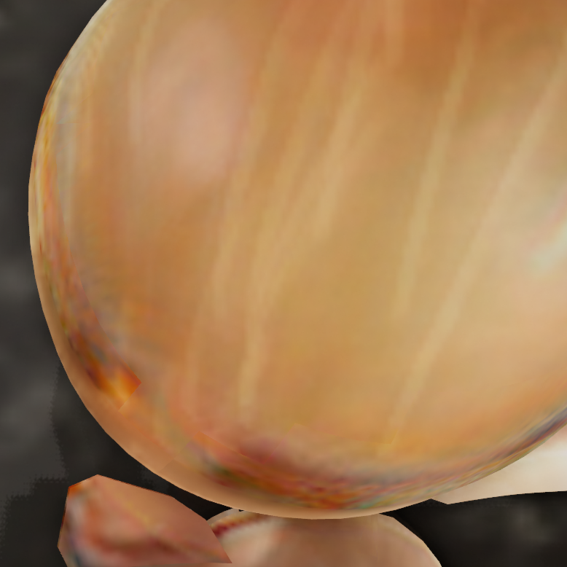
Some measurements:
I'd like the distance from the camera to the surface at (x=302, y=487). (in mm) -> 84 mm
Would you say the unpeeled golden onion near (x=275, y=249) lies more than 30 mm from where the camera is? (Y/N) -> Y
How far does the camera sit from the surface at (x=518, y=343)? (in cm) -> 8.1 cm
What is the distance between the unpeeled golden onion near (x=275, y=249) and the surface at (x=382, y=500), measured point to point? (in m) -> 0.025 m
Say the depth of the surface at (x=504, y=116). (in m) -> 0.078 m
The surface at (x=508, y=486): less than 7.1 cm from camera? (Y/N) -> N
